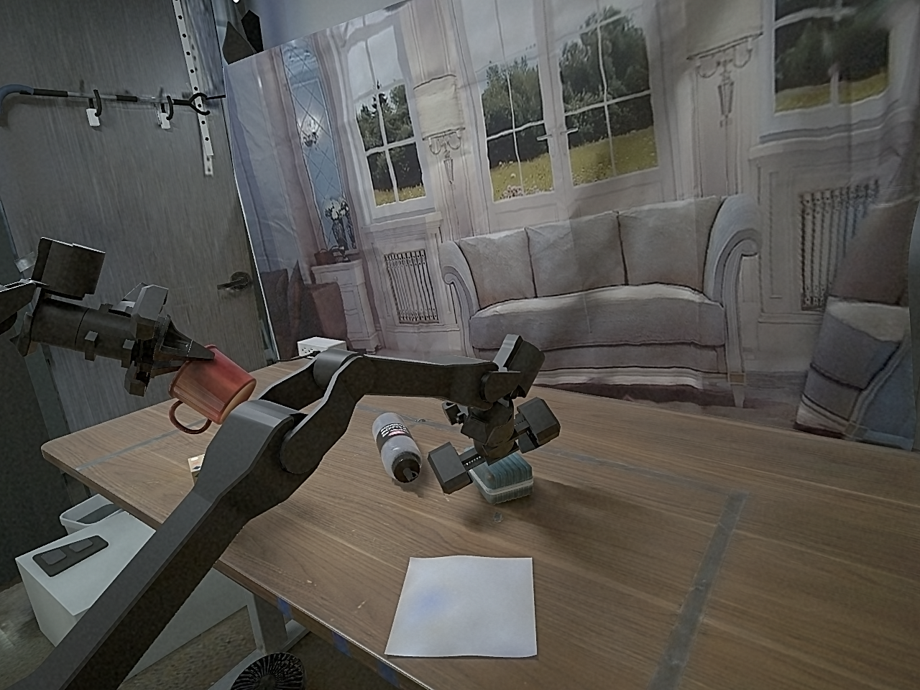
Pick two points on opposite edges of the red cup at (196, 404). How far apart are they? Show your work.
Physical size ≈ 12.1 cm
Endpoints: (177, 428), (232, 361)
Apparent size = √((232 − 177)² + (428 − 361)²) = 87 px
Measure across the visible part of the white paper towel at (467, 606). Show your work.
Physical size ≈ 15.3 cm
Endpoints: (397, 606), (534, 606)
Apparent size = 534 − 397 = 137 px
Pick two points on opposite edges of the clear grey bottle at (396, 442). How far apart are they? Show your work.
Physical size ≈ 6.0 cm
Endpoints: (378, 451), (411, 436)
Apparent size = √((411 − 378)² + (451 − 436)²) = 36 px
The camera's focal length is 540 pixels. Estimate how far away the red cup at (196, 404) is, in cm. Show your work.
Distance = focal length × physical size ÷ apparent size = 540 × 12.1 ÷ 87 = 75.1 cm
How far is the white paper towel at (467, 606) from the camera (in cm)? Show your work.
Distance = focal length × physical size ÷ apparent size = 540 × 15.3 ÷ 137 = 60.3 cm
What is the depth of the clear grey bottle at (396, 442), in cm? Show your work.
Distance = focal length × physical size ÷ apparent size = 540 × 6.0 ÷ 36 = 90.0 cm
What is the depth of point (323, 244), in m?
1.539
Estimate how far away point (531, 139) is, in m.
1.061
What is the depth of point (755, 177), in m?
0.879
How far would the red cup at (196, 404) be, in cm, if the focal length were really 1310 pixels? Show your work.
Distance = focal length × physical size ÷ apparent size = 1310 × 12.1 ÷ 87 = 182.2 cm
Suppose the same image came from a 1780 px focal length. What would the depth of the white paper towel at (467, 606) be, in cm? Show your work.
Distance = focal length × physical size ÷ apparent size = 1780 × 15.3 ÷ 137 = 198.8 cm
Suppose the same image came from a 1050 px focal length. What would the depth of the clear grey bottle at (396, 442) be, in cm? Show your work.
Distance = focal length × physical size ÷ apparent size = 1050 × 6.0 ÷ 36 = 175.0 cm
